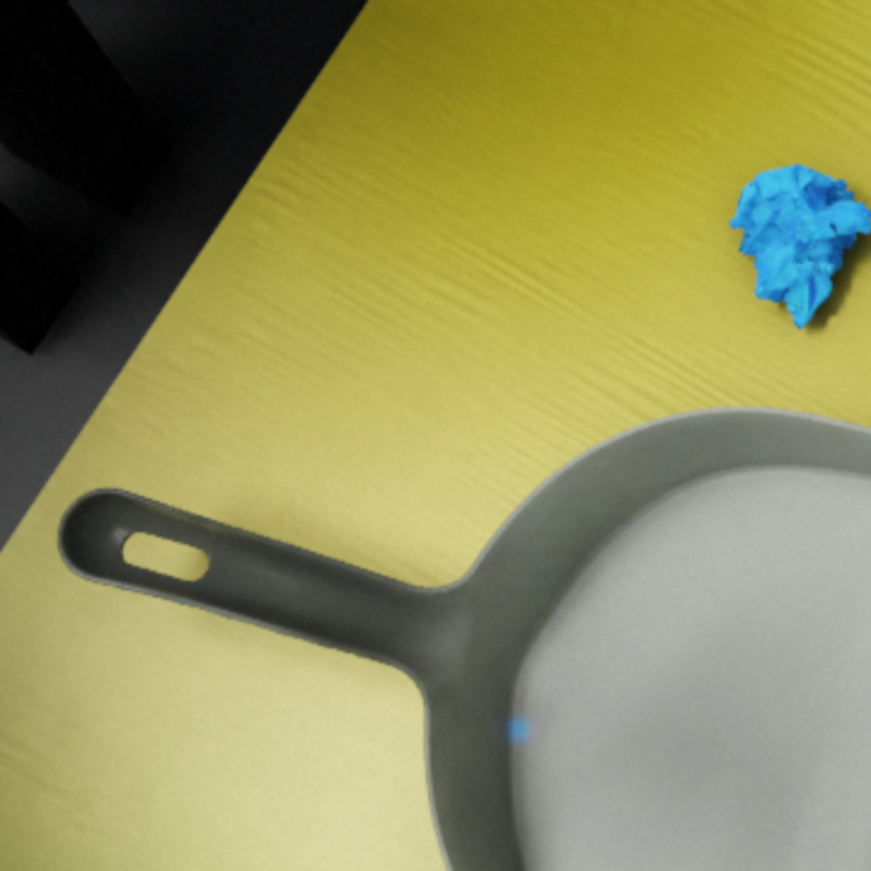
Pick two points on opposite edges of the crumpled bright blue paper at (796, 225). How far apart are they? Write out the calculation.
Physical size ≈ 4.4 cm
Edge pixels: (754, 285), (832, 176)
Size in the image = √((832 − 754)² + (285 − 176)²) = 134 px
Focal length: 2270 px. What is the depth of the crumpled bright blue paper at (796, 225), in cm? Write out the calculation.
Distance from the camera = focal length × physical size / size in the image = 2270 × 4.4 / 134 = 74.5 cm
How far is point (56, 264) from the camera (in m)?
1.250
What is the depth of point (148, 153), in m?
1.283
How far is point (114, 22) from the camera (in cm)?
132.7
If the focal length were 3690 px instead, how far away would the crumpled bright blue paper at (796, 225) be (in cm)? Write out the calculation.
Distance from the camera = focal length × physical size / size in the image = 3690 × 4.4 / 134 = 121.2 cm
